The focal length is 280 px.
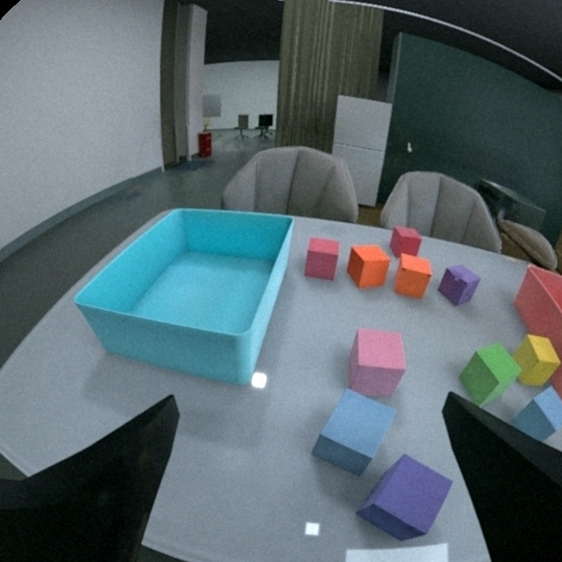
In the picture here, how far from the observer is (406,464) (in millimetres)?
199

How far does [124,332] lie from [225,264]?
0.929 ft

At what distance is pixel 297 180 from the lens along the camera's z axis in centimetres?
100.3

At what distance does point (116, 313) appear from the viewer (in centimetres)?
29.5

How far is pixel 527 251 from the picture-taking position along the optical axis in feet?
3.85

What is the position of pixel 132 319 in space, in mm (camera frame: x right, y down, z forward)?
(-172, 41, 294)

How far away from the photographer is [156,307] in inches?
17.82

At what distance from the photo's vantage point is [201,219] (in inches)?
22.39

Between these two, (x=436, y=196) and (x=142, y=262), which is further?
(x=436, y=196)

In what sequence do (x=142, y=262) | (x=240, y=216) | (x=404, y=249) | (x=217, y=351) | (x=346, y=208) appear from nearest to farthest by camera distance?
1. (x=217, y=351)
2. (x=142, y=262)
3. (x=240, y=216)
4. (x=404, y=249)
5. (x=346, y=208)

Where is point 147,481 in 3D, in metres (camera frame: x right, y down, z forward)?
(-0.042, 0.059, 0.064)

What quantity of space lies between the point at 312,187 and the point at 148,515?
40.00 inches

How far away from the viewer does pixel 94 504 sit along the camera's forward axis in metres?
0.04

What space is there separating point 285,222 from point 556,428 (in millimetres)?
562

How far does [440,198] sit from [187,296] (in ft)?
3.14

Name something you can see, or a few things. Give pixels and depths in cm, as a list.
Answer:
- yellow block (540,352): 30.4 cm
- turquoise bin (215,299): 47.6 cm
- orange block (413,283): 49.3 cm
- blue block (363,436): 22.6 cm
- green block (498,375): 27.6 cm
- purple block (395,506): 16.7 cm

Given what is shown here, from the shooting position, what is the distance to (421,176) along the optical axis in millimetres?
891

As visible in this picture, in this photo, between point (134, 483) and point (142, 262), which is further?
point (142, 262)
